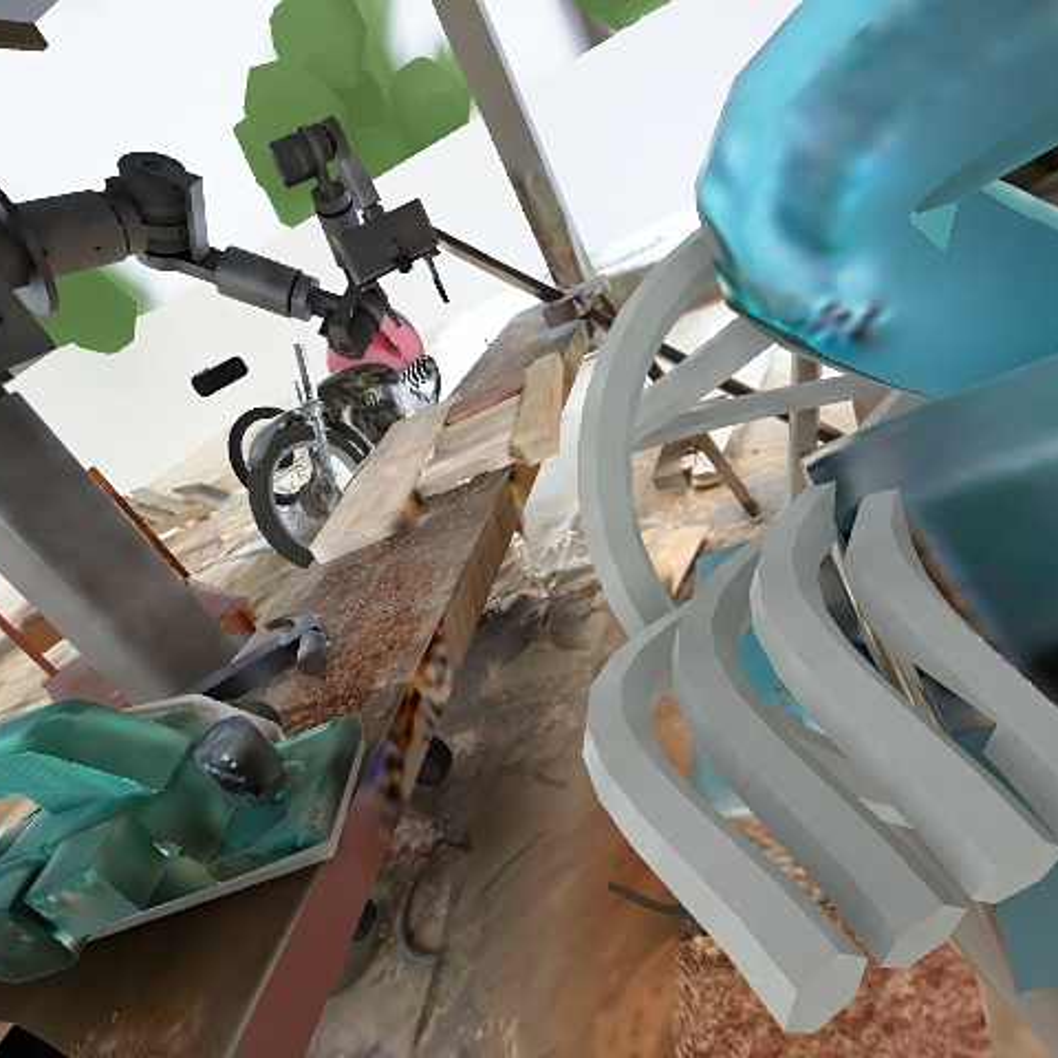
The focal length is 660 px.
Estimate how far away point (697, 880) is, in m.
0.068
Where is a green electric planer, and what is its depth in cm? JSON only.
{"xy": [89, 768], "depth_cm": 41.1}
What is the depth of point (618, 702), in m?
0.091
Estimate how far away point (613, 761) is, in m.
0.082
